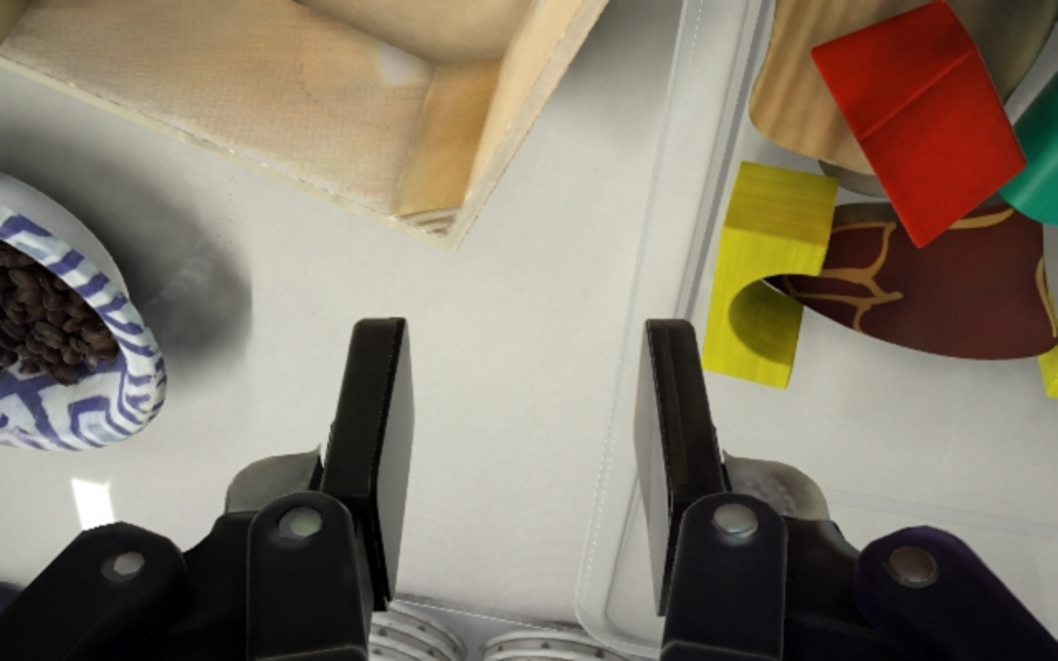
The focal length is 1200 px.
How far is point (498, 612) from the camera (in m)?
0.59
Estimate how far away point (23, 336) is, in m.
0.44
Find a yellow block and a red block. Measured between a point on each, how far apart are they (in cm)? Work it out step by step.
Yellow block: at (779, 232), depth ≈ 31.6 cm
Red block: at (936, 167), depth ≈ 27.1 cm
Offset across the image ≈ 2.8 cm
Depth offset = 31.6 − 27.1 = 4.5 cm
Distance = √(offset across the image² + depth offset²) = √(2.8² + 4.5²) = 5.3 cm
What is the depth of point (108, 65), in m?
0.28
